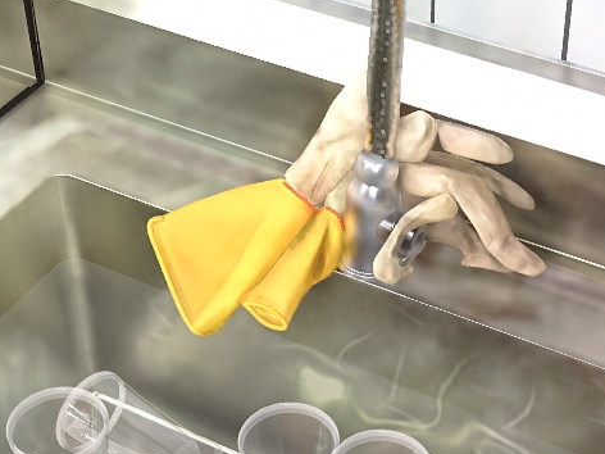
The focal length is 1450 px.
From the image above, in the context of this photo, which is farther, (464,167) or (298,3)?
(298,3)

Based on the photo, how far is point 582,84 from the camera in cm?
98.1

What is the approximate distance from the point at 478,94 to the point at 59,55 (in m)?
0.378

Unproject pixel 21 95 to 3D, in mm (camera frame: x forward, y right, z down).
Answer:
(1219, -236, -110)

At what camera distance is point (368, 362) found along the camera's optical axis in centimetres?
108.1

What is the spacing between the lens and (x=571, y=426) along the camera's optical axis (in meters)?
1.007

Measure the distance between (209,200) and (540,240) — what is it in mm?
242

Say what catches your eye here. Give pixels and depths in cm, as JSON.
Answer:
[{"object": "rubber gloves", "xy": [228, 230], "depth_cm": 105.5}]

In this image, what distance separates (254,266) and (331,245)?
5.7cm

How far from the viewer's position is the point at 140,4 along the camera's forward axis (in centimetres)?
113.0

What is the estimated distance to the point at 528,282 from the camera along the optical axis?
1.028 m

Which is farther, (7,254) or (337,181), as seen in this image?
(7,254)

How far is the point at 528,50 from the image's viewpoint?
99.5cm

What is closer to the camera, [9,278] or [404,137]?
[404,137]

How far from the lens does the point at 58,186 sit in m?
1.150

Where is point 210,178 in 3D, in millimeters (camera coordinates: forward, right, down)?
(1133, -71, -38)

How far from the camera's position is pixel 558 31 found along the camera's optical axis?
97.3 centimetres

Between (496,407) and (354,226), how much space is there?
0.166 meters
